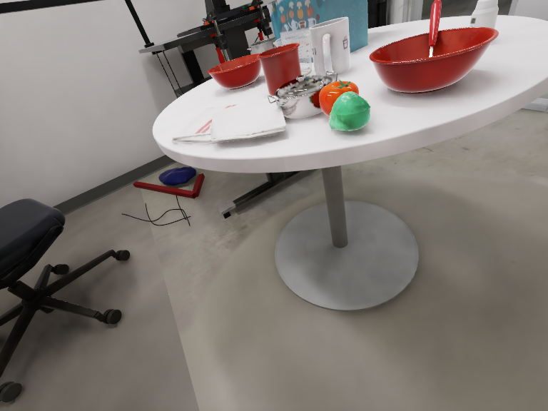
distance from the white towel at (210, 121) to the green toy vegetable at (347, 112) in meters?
0.286 meters
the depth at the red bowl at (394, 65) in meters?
0.346 meters
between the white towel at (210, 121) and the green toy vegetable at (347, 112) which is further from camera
the white towel
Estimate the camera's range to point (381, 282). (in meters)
0.912 meters
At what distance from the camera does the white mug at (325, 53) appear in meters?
0.498 meters
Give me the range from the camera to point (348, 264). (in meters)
0.998 meters
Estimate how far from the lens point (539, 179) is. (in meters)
1.114 meters
